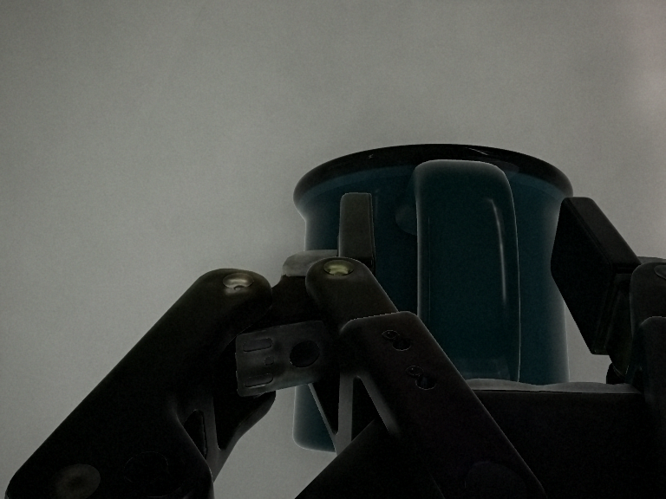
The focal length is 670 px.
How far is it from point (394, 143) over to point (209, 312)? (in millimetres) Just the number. 225
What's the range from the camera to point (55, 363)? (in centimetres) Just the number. 29.0
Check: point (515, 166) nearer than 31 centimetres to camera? yep
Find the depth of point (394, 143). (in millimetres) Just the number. 319
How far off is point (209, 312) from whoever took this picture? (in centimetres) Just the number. 10.9
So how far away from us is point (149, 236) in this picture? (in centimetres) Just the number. 30.7
